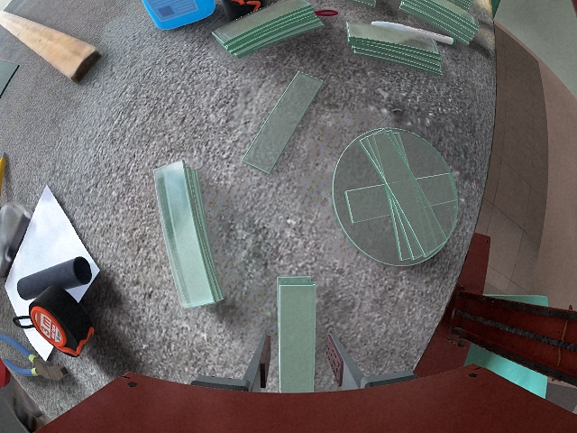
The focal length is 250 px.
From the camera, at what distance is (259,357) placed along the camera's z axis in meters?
0.141

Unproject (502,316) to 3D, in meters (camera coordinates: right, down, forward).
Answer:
(0.577, 0.268, 0.476)

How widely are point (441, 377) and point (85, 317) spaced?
12.19 inches

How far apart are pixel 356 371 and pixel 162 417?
3.99 inches

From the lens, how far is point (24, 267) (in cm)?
21.8

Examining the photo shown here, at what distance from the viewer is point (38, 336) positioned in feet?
0.668

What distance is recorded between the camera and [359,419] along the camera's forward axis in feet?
0.205

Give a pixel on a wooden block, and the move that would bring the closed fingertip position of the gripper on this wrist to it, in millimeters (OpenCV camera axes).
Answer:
(83, 53), offset (-324, -355, 55)

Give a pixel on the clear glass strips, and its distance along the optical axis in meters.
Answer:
(291, 356), 0.191 meters

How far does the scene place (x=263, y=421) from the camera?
0.064 meters

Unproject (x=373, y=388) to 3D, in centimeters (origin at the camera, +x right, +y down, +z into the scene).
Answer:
(3.4, 6.9, 8.2)

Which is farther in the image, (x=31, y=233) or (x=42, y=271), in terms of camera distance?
(x=31, y=233)

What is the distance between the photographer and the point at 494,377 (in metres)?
0.066

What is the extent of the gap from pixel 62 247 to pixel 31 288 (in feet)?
0.234

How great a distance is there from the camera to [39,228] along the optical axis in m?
0.223

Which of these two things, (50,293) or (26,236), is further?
(26,236)

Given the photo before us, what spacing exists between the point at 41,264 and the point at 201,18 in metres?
0.399

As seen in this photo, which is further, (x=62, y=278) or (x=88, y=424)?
(x=62, y=278)

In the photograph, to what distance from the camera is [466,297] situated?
62.2 centimetres
